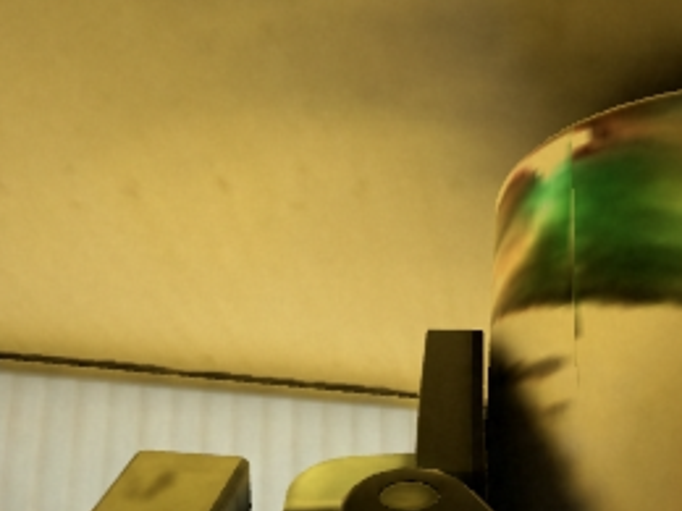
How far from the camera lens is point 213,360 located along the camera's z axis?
0.928 feet

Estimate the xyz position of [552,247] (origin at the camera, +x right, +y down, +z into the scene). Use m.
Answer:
(0.022, -0.001, 0.145)

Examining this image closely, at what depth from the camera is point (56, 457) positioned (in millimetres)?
276

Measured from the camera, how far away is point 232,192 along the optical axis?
0.202m

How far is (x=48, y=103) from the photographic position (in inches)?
7.03

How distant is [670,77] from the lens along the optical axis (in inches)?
6.34

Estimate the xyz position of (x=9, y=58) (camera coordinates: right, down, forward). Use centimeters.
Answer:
(-3.9, -2.3, 16.8)

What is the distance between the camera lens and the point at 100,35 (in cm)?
16.1

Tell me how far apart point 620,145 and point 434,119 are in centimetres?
3.7

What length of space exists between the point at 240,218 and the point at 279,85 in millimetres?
44

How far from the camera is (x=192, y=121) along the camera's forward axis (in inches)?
7.11

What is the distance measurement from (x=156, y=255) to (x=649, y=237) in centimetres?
10.9

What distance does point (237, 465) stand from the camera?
0.385 ft

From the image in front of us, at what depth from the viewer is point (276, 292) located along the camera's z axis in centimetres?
24.1

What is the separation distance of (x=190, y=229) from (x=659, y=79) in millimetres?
83

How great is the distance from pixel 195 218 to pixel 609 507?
100 mm

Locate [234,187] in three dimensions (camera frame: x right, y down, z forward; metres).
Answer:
(-0.015, -0.010, 0.200)
